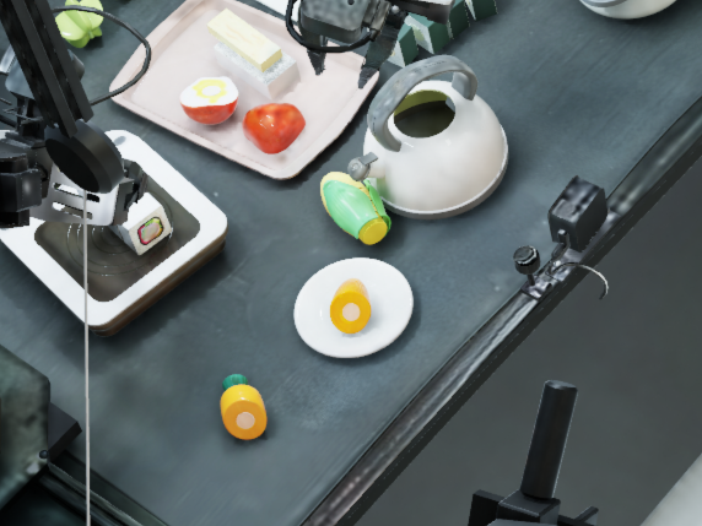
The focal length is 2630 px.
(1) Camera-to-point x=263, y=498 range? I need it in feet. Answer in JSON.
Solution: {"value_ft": 6.9}
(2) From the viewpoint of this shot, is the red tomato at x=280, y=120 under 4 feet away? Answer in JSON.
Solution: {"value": false}
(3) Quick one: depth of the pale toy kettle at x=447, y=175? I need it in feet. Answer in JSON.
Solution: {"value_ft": 7.2}
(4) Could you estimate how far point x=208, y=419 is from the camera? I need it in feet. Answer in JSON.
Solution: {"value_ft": 7.1}
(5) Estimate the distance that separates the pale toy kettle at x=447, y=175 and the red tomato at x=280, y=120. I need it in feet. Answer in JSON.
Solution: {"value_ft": 0.6}
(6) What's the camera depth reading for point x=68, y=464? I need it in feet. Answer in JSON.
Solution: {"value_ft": 7.1}
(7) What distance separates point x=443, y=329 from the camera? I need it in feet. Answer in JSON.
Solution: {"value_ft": 7.1}
